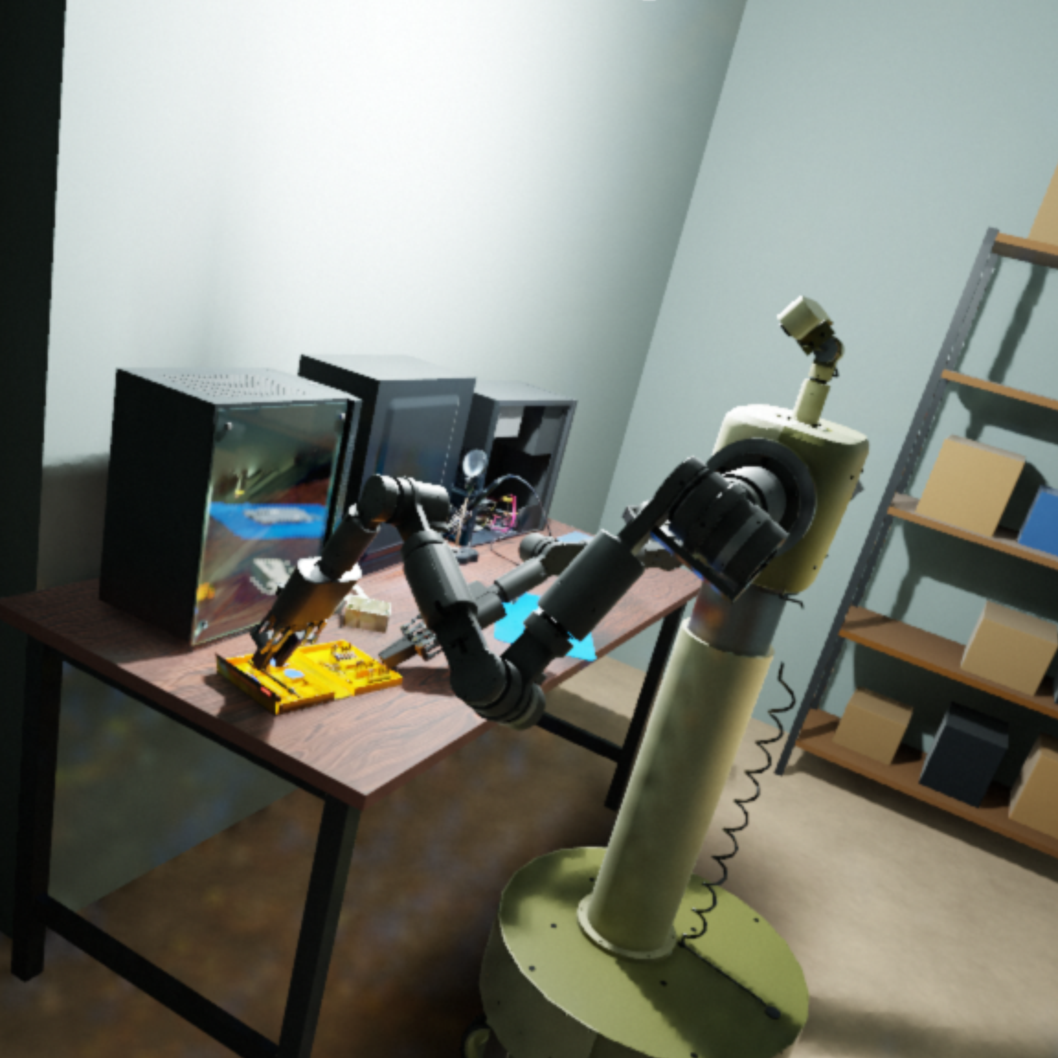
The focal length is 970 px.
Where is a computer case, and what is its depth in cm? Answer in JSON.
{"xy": [252, 509], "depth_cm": 151.9}
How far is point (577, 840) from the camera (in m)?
2.686
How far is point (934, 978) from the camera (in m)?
2.512
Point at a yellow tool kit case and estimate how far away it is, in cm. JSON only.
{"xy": [329, 678], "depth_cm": 153.6}
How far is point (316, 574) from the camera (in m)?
1.285
